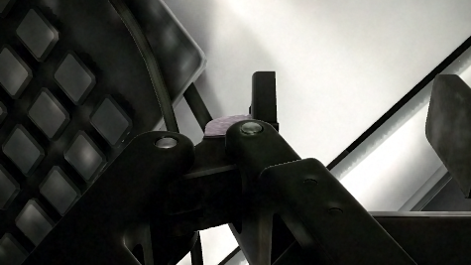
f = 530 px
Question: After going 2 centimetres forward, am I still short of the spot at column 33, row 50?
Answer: Yes.

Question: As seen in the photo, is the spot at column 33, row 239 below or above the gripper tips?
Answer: Below.

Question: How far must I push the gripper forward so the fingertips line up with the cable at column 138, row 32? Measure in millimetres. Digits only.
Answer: 38

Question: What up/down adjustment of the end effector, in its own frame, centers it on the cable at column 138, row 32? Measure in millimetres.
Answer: up 11

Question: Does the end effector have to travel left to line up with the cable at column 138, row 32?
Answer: Yes.

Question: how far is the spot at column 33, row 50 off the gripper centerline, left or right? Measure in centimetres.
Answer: left 11

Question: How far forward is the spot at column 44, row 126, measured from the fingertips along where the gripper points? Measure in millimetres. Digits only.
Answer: 29

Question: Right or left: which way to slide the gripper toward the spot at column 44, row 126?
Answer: left

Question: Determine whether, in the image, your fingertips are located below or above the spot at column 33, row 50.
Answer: Below.

